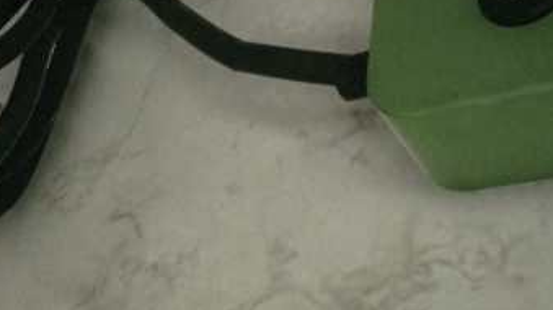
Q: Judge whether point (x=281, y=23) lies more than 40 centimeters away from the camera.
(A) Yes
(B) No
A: (B)
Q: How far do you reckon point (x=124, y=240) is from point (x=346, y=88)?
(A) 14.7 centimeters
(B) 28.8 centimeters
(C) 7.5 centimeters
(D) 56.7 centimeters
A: (C)
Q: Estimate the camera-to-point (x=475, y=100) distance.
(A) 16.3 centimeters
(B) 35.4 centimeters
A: (A)
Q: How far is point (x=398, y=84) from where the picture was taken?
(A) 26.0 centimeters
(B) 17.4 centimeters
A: (B)
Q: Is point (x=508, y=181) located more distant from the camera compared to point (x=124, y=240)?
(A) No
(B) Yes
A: (A)
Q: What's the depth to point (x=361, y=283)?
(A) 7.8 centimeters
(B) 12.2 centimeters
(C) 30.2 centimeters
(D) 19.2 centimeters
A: (D)
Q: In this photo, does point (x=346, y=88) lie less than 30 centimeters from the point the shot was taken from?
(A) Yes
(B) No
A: (A)
